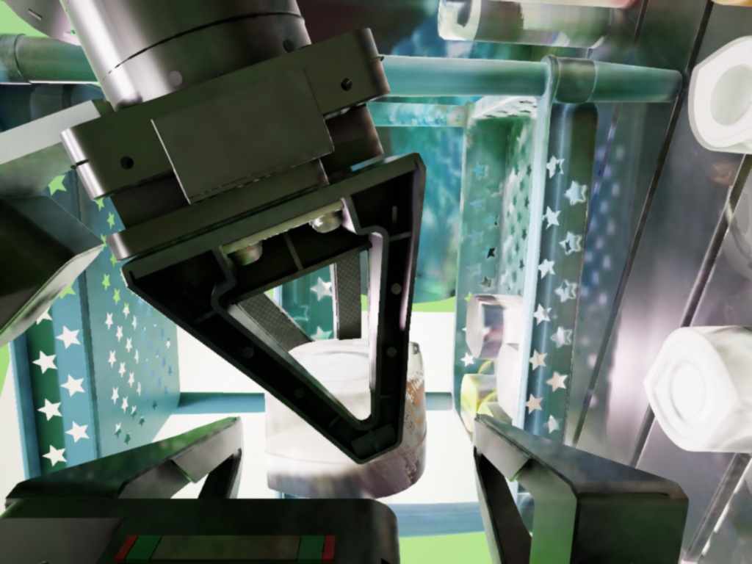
How far is the blue plastic rack near (581, 81) displaced vertically from the end effector's aim, in the end effector frame?
Up 12.5cm

State the lateral offset of the blue plastic rack near (581, 81) with respect to the gripper tips.
Right 11.3cm

Looking at the gripper, is the spot at pixel (742, 369) off to its left or its right?
Right

How far is the spot at pixel (444, 405) laterally from where the fingertips are?
Right 7.1cm

Find the gripper displacement, left-right and up-down in the camera view, that aligns it with the spot at pixel (637, 158).
Right 17.2cm, then up 8.4cm

Tell me how much farther the gripper must advance to line up with the blue plastic rack near (581, 81).
13.9cm

In gripper-forward terms, how far away is the spot at pixel (637, 158) from the tips?
18.9cm

